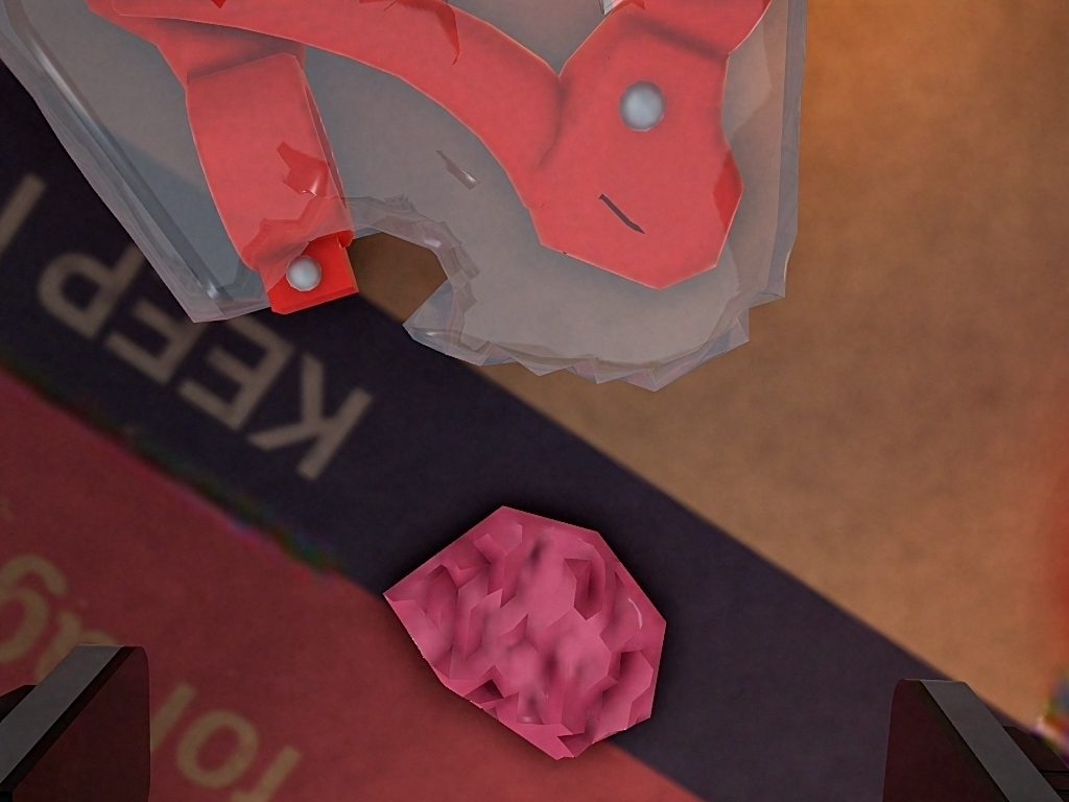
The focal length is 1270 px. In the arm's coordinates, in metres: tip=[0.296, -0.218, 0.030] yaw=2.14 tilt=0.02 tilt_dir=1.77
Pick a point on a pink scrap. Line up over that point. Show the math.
Pink scrap: at (568, 605)
Spot straight below the gripper: (520, 476)
Gap right in the picture ≈ 0.012 m
Gap up in the picture ≈ -0.024 m
Picture right, in the arm's axes = (cos(yaw), sin(yaw)) = (cos(2.14), sin(2.14)) = (-0.539, 0.842)
Picture up, in the arm's axes = (-sin(yaw), cos(yaw)) = (-0.842, -0.539)
Move = gap right × picture right + gap up × picture up = 0.012 × (-0.539, 0.842) + (-0.024) × (-0.842, -0.539) = (0.014, 0.023) m
Goal = tip + move = (0.296, -0.218) + (0.014, 0.023) = (0.310, -0.195) m
Length of the move = √(0.014² + 0.023²) = 0.027 m
Lined up to begin with (within 0.02 m)? 0.027 ≥ 0.02, so no
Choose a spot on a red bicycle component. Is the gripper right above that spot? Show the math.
Red bicycle component: at (325, 266)
Spot straight below the gripper: (520, 476)
Gap right in the picture ≈ -0.036 m
Gap up in the picture ≈ 0.046 m
Picture right, in the arm's axes = (cos(yaw), sin(yaw)) = (cos(2.14), sin(2.14)) = (-0.539, 0.842)
Picture up, in the arm's axes = (-sin(yaw), cos(yaw)) = (-0.842, -0.539)
Move = gap right × picture right + gap up × picture up = -0.036 × (-0.539, 0.842) + 0.046 × (-0.842, -0.539) = (-0.019, -0.055) m
Goal = tip + move = (0.296, -0.218) + (-0.019, -0.055) = (0.277, -0.273) m
Length of the move = √((-0.019)² + (-0.055)²) = 0.058 m
Lined up (within 0.02 m)? 0.058 ≥ 0.02, so no
